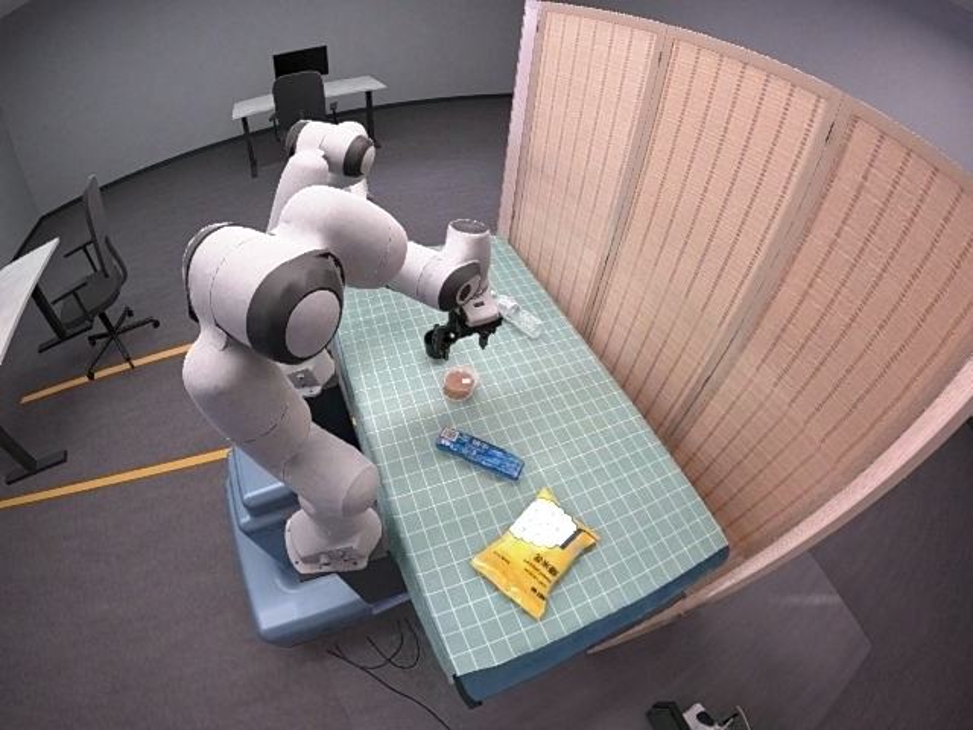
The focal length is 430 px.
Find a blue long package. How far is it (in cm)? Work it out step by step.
Position in the image: (496, 455)
Opposite edges: (437, 435), (521, 471)
Apparent span = sqrt((521 - 437)^2 + (471 - 435)^2) = 91 px
Physical span ≈ 21.5 cm
Depth = focal length * physical span / apparent span = 430 * 21.5 / 91 = 101.6 cm
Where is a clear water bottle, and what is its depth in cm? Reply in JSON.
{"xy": [520, 317], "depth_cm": 130.1}
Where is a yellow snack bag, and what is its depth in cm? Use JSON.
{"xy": [545, 548], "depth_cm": 83.6}
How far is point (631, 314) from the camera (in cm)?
127.2
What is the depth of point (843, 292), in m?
0.67
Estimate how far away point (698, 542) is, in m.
0.90
